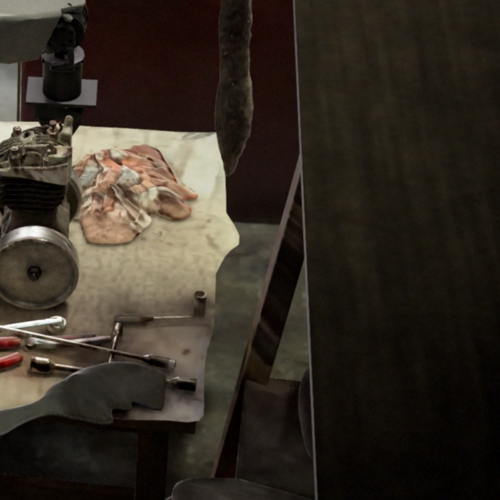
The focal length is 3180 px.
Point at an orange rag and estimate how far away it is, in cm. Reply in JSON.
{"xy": [124, 198], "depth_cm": 471.7}
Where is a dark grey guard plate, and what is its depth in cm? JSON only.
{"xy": [89, 394], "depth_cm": 434.8}
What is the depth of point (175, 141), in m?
4.874
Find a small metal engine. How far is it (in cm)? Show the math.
Pixel: (10, 255)
Edges: (14, 305), (20, 134)
Size in the image = √((20 - 14)² + (305 - 134)²) = 171 px
Actual size ≈ 24.7 cm
Depth = focal length × actual size / size in the image = 3180 × 24.7 / 171 = 459.3 cm
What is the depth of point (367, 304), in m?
3.239
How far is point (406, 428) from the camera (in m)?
3.088
